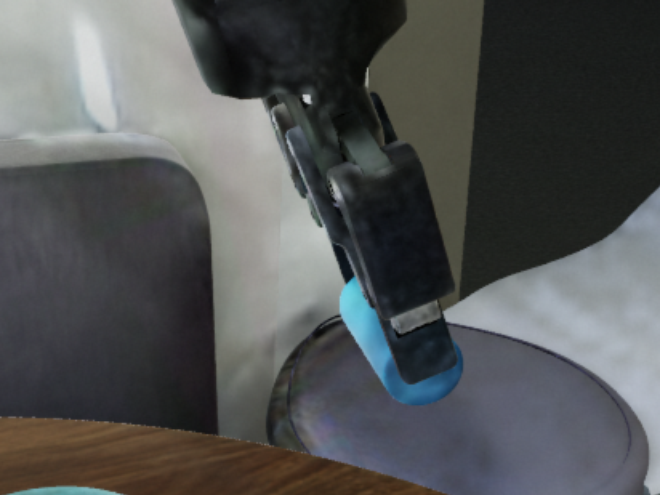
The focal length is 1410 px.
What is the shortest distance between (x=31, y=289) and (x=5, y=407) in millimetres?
148

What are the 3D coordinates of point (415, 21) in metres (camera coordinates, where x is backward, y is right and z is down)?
(-2.115, 0.128, -0.338)

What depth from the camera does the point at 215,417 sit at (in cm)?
180.8

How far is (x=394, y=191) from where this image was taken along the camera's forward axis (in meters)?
0.448

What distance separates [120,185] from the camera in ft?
5.610

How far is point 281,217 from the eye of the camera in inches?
85.72

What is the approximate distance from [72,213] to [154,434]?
106.0 cm

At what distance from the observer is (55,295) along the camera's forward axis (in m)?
1.705

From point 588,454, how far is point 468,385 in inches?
8.26

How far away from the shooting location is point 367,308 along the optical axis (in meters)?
0.549

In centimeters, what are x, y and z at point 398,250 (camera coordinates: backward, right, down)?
(-46.1, 2.2, 0.1)

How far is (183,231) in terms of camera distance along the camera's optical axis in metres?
1.748

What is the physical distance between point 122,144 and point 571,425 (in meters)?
0.697

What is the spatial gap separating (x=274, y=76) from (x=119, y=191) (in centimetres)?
127.1

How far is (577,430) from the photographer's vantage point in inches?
74.72

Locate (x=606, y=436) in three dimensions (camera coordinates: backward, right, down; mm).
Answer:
(-1887, 359, 245)

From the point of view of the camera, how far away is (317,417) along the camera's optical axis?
1891 mm
